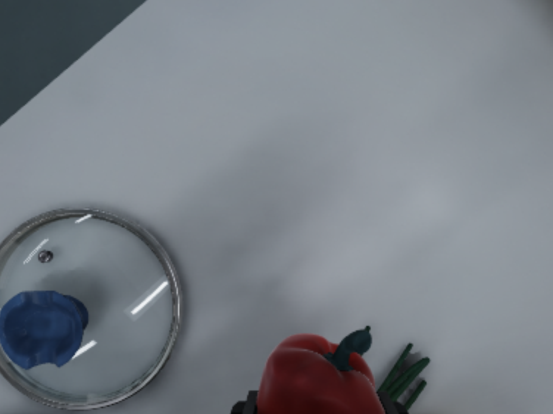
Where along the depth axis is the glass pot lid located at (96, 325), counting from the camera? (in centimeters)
The glass pot lid located at (96, 325) sits about 29.5 cm away.

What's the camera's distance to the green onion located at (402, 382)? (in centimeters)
Its depth is about 28.8 cm.

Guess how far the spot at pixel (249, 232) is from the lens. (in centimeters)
Somewhere near 31.0 cm.

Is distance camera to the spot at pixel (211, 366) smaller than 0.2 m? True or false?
false

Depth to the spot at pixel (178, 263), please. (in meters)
I'd estimate 0.315 m.

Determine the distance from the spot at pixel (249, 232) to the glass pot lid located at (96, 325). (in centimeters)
Close to 14.2 cm.

